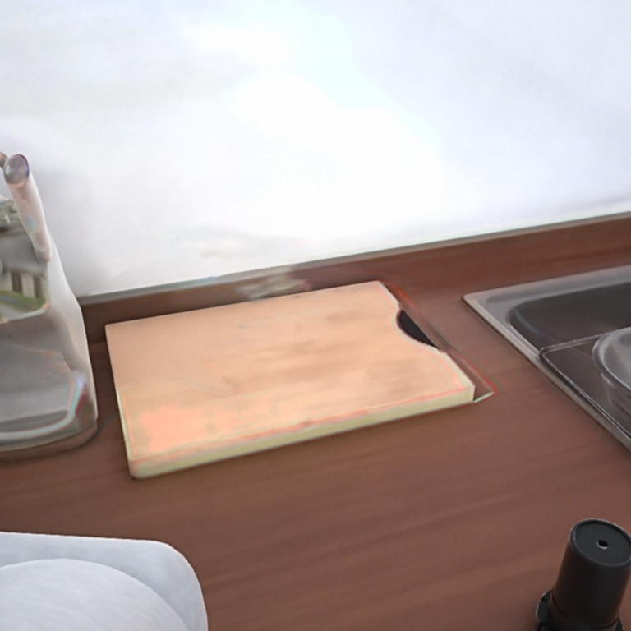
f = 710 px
In camera coordinates, the white handled knife at [27, 187] has a depth of 47.7 cm.
Measured from the camera, the wooden cutting board at [203, 395] is 69.3 cm away.
As the crow flies, the steel sink at [569, 297] to the spot at pixel [481, 66] is 31.4 cm.
